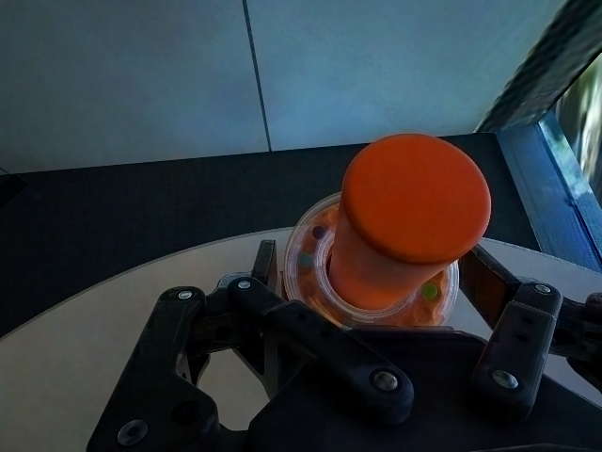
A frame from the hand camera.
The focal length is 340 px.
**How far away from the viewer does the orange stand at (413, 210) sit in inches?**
3.5

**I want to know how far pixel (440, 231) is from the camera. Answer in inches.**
3.4

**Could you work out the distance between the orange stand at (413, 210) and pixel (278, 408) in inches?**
2.3

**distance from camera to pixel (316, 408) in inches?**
2.9

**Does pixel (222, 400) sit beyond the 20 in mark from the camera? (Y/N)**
N

